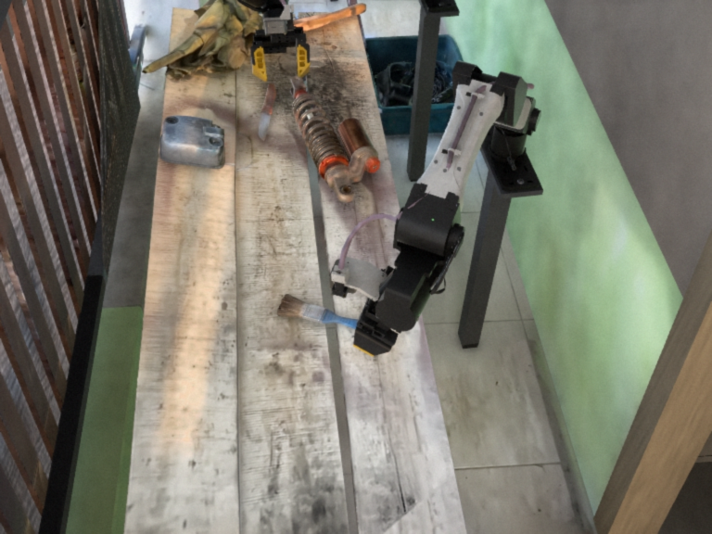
### Distance from camera: which is greater, the wooden wire brush seen at (359, 9) or the blue handled paint brush seen at (299, 311)?
the wooden wire brush

### Distance from camera: which is greater, pixel (129, 211) or the grey metal cover seen at (198, 136)?
pixel (129, 211)

### Distance from camera: which is greater, the grey shock absorber seen at (340, 173) or pixel (574, 42)?
pixel (574, 42)

### Distance from camera: which is greater, the brown handled knife seen at (267, 115) or pixel (678, 420)?
the brown handled knife seen at (267, 115)

### Distance from camera: which is greater, pixel (24, 178) or pixel (87, 390)?
pixel (87, 390)

### Say the depth of pixel (105, 438). A rough figure will do. Write numbers in words.
one hundred forty-five centimetres

